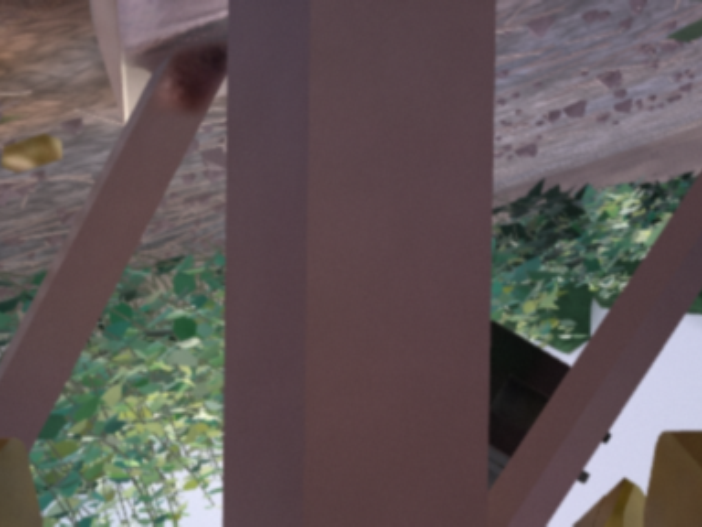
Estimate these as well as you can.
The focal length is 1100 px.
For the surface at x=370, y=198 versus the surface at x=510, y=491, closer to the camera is the surface at x=370, y=198.
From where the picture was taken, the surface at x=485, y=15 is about 9.1cm away.
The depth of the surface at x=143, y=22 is 22.1cm.
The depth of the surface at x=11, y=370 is 24.0cm.
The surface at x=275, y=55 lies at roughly 8.9cm from the camera.
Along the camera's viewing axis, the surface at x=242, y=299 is 9.5cm out.
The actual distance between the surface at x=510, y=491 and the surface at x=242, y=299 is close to 19.4cm.
